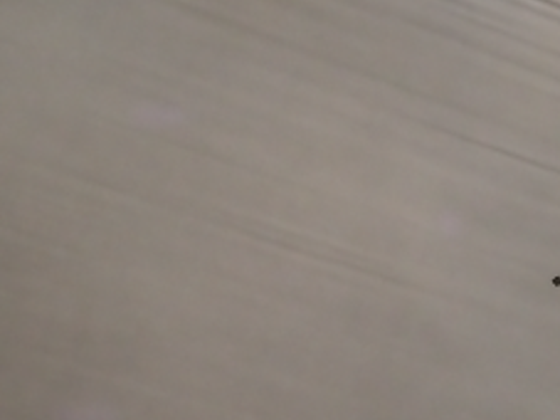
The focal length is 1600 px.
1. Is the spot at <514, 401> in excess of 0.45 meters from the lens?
No
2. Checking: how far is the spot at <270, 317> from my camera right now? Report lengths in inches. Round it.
Roughly 13 inches
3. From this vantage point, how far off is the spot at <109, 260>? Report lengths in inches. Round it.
Roughly 13 inches
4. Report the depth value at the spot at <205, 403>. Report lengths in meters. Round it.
Roughly 0.34 meters
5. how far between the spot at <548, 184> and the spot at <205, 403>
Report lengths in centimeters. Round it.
Roughly 9 centimeters
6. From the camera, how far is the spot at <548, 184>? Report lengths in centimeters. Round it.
Roughly 32 centimeters
